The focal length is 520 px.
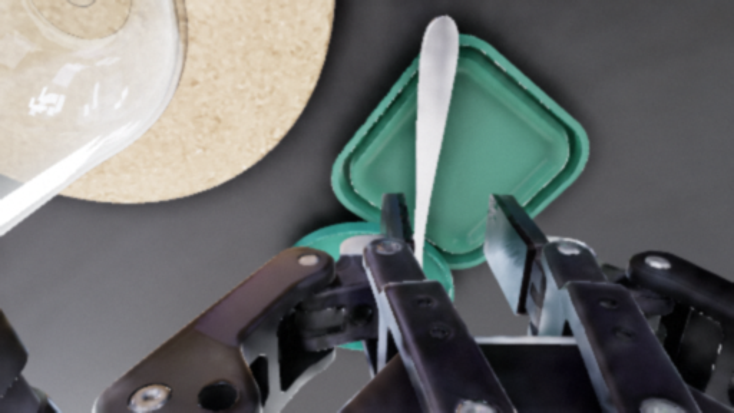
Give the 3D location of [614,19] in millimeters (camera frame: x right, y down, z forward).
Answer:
(94, -71, 199)

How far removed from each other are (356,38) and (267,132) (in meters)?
0.05

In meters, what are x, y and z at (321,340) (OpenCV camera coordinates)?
(-0.010, 0.031, 0.119)

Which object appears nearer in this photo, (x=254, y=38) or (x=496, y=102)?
(x=254, y=38)

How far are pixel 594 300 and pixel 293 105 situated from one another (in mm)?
141

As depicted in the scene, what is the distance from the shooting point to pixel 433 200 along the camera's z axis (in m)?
0.24

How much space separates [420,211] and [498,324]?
0.11 m

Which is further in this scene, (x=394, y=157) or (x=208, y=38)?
(x=394, y=157)

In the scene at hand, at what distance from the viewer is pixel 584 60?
0.681 ft

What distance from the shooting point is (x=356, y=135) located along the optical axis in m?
0.21

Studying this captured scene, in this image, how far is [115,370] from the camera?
1.000 ft

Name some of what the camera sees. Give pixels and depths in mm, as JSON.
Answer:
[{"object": "metal utensil", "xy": [446, 36], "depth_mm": 182}]

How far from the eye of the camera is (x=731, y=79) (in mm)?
213

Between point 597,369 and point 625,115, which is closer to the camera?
point 597,369

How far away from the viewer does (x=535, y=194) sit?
0.23 metres

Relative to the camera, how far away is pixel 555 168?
0.738ft

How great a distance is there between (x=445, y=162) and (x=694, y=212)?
127 mm

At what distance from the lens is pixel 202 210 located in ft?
0.80
